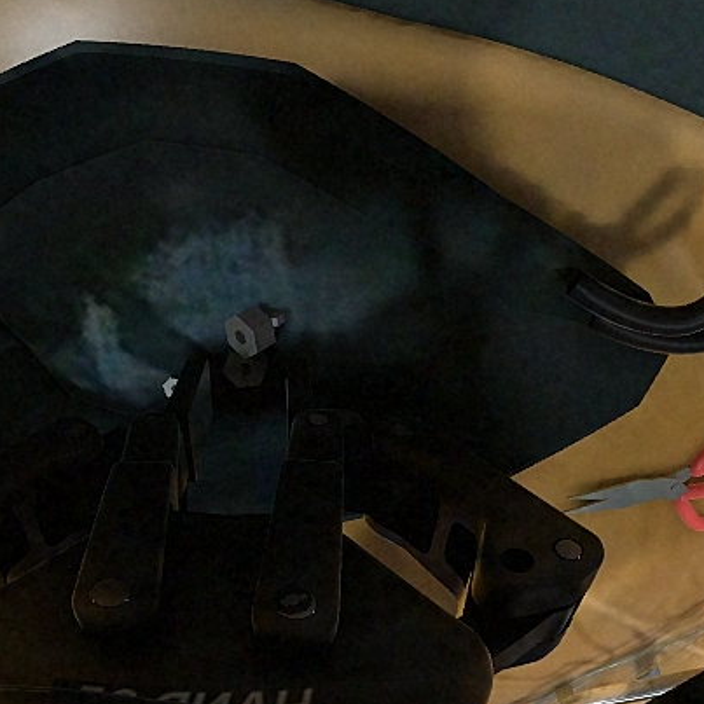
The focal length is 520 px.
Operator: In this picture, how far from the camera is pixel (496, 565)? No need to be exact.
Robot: 8 centimetres.
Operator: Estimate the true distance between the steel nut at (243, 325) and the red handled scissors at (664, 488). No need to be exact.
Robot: 23 centimetres.
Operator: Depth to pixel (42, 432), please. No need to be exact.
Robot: 10 centimetres.
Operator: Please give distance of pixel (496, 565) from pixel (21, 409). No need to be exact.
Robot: 16 centimetres.
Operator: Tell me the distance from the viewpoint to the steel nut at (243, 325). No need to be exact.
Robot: 15 centimetres.
